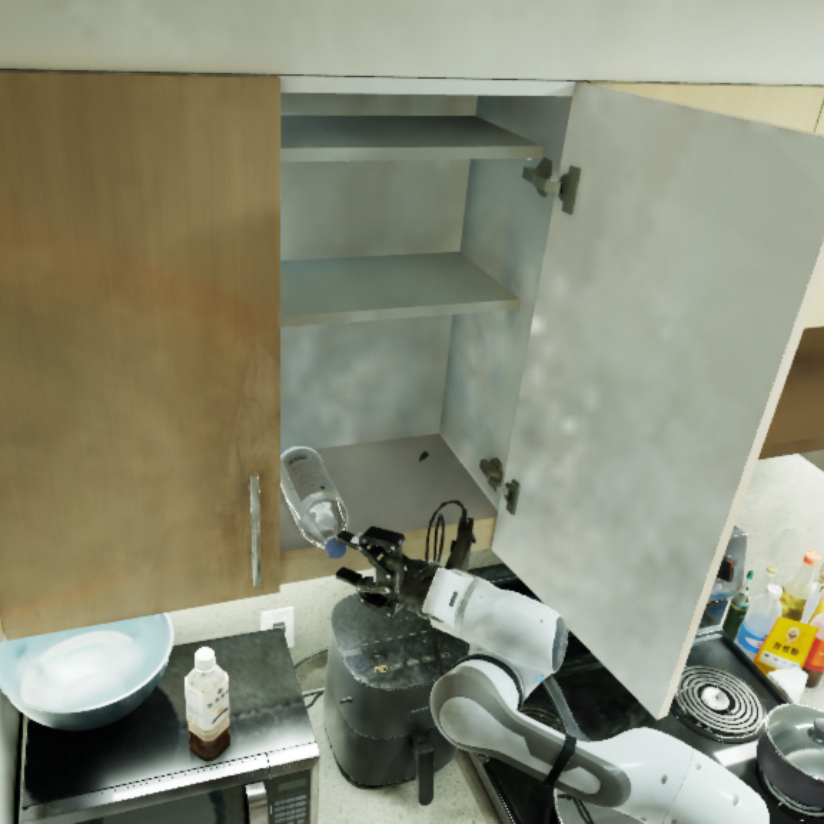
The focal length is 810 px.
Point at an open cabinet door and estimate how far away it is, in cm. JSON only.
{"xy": [618, 384], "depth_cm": 107.3}
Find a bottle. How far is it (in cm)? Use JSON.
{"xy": [212, 740], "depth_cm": 134.0}
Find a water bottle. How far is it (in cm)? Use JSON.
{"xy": [318, 495], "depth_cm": 127.7}
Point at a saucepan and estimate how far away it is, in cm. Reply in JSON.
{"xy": [784, 773], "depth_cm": 160.8}
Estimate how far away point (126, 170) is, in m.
0.911
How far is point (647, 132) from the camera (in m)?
0.961
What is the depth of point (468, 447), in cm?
149.7
